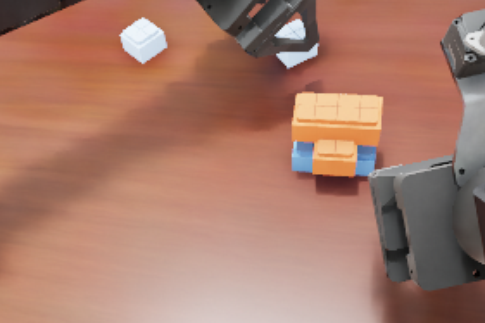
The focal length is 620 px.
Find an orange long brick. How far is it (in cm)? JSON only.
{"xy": [365, 116], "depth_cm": 44.9}
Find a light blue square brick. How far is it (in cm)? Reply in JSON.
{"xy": [138, 45], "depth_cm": 59.8}
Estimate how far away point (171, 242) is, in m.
0.492
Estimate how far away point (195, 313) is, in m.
0.455
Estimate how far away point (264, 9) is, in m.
0.467
